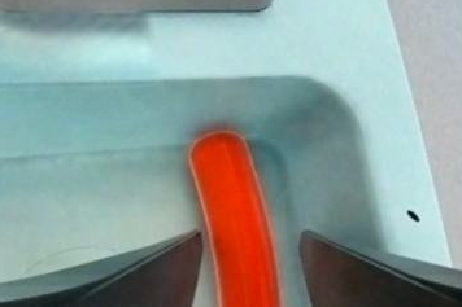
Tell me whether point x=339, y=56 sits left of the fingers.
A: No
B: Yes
A
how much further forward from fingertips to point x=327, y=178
1.3 centimeters.
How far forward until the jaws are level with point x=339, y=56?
2.2 centimeters.
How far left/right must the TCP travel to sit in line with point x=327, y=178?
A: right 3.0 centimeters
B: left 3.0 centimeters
A
